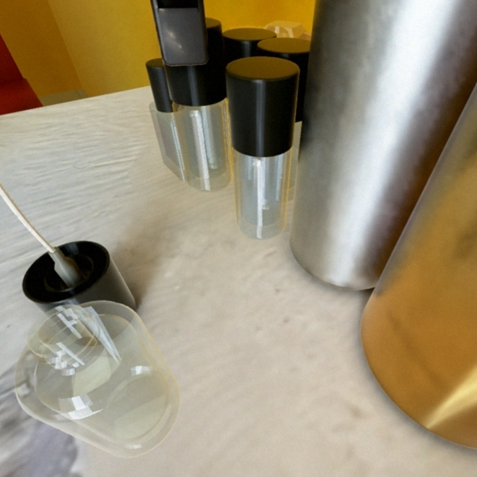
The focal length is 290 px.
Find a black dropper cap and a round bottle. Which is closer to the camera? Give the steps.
Black dropper cap: at (89, 268), depth ≈ 13.2 cm
Round bottle: at (200, 151), depth ≈ 17.7 cm
Depths: 13.2 < 17.7
Closer to the camera: black dropper cap
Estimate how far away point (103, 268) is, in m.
0.13
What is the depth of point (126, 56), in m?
1.09
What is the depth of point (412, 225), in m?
0.09
